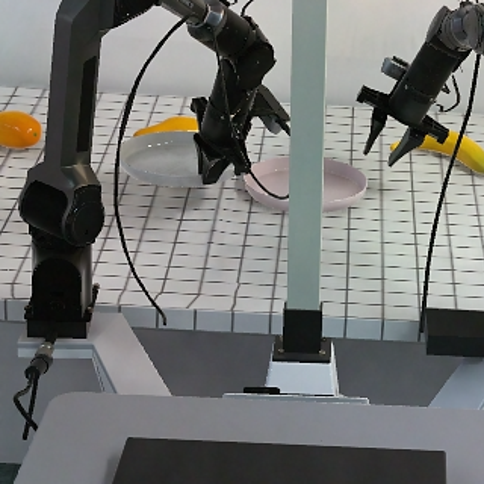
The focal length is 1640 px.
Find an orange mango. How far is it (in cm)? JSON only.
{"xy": [17, 133], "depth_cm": 248.4}
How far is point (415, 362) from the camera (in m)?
3.018
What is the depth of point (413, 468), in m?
1.603
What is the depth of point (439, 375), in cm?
303.0
